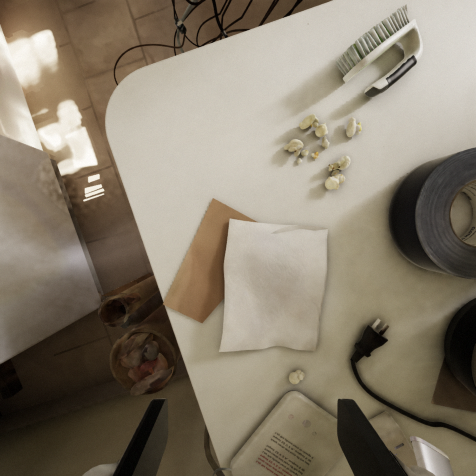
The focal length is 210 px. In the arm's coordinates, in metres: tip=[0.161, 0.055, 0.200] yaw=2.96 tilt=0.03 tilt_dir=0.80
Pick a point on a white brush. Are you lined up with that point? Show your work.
White brush: at (409, 36)
Where the gripper would land: (245, 293)
Offset right in the picture ~ 0.203 m
Offset up in the picture ~ 0.326 m
Picture right, in the arm's axes = (cos(yaw), sin(yaw)) = (cos(2.96), sin(2.96)) = (-0.984, 0.181)
Picture up, in the arm's axes = (-sin(yaw), cos(yaw)) = (-0.181, -0.984)
Move = offset right * picture right + offset up * picture up = 0.203 * (-0.984, 0.181) + 0.326 * (-0.181, -0.984) = (-0.259, -0.284) m
Target = tip + move = (0.161, 0.055) + (-0.259, -0.284) = (-0.098, -0.229) m
Distance to move = sqrt((-0.259)**2 + (-0.284)**2) = 0.384 m
Lined up (within 0.02 m)? 0.384 >= 0.02, so no
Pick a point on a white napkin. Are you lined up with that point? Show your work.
White napkin: at (271, 309)
Where the gripper would land: (245, 293)
Offset right in the picture ~ 0.038 m
Offset up in the picture ~ -0.025 m
Picture right, in the arm's axes = (cos(yaw), sin(yaw)) = (cos(2.96), sin(2.96)) = (-0.984, 0.181)
Picture up, in the arm's axes = (-sin(yaw), cos(yaw)) = (-0.181, -0.984)
Move = offset right * picture right + offset up * picture up = 0.038 * (-0.984, 0.181) + (-0.025) * (-0.181, -0.984) = (-0.033, 0.031) m
Target = tip + move = (0.161, 0.055) + (-0.033, 0.031) = (0.128, 0.086) m
Distance to move = sqrt((-0.033)**2 + 0.031**2) = 0.045 m
Lined up (within 0.02 m)? 0.045 >= 0.02, so no
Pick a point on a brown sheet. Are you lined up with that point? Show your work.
Brown sheet: at (207, 258)
Where the gripper would land: (245, 293)
Offset right in the picture ~ -0.052 m
Offset up in the picture ~ 0.046 m
Picture right, in the arm's axes = (cos(yaw), sin(yaw)) = (cos(2.96), sin(2.96)) = (-0.984, 0.181)
Picture up, in the arm's axes = (-sin(yaw), cos(yaw)) = (-0.181, -0.984)
Move = offset right * picture right + offset up * picture up = -0.052 * (-0.984, 0.181) + 0.046 * (-0.181, -0.984) = (0.043, -0.055) m
Target = tip + move = (0.161, 0.055) + (0.043, -0.055) = (0.204, 0.000) m
Distance to move = sqrt(0.043**2 + (-0.055)**2) = 0.070 m
Lined up (within 0.02 m)? 0.070 >= 0.02, so no
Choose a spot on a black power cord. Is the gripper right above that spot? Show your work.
Black power cord: at (373, 338)
Where the gripper would land: (245, 293)
Offset right in the picture ~ 0.170 m
Offset up in the picture ~ -0.057 m
Picture right, in the arm's axes = (cos(yaw), sin(yaw)) = (cos(2.96), sin(2.96)) = (-0.984, 0.181)
Picture up, in the arm's axes = (-sin(yaw), cos(yaw)) = (-0.181, -0.984)
Move = offset right * picture right + offset up * picture up = 0.170 * (-0.984, 0.181) + (-0.057) * (-0.181, -0.984) = (-0.157, 0.087) m
Target = tip + move = (0.161, 0.055) + (-0.157, 0.087) = (0.004, 0.142) m
Distance to move = sqrt((-0.157)**2 + 0.087**2) = 0.179 m
Lined up (within 0.02 m)? 0.179 >= 0.02, so no
